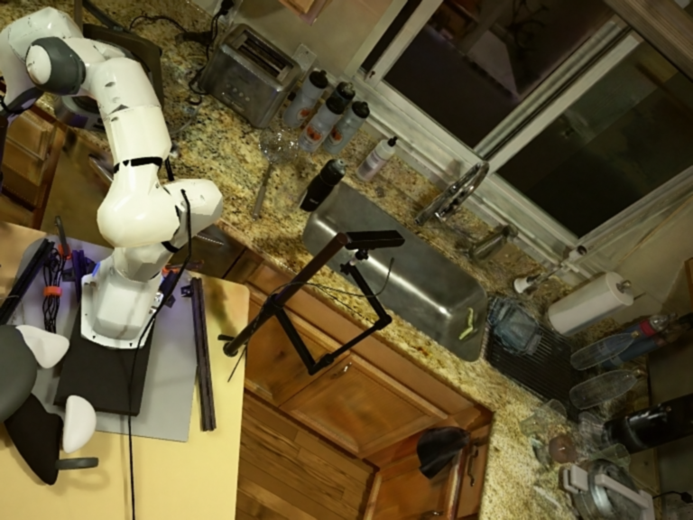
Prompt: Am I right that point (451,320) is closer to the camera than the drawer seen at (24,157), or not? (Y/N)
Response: N

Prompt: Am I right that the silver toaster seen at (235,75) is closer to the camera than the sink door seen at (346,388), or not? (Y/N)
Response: Y

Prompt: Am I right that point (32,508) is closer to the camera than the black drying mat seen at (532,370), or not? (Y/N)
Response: Y

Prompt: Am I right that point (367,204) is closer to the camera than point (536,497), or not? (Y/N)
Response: N

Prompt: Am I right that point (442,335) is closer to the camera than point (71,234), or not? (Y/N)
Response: N

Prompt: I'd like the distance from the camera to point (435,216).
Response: 2.07 metres

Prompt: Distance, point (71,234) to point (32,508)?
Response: 1.06 metres

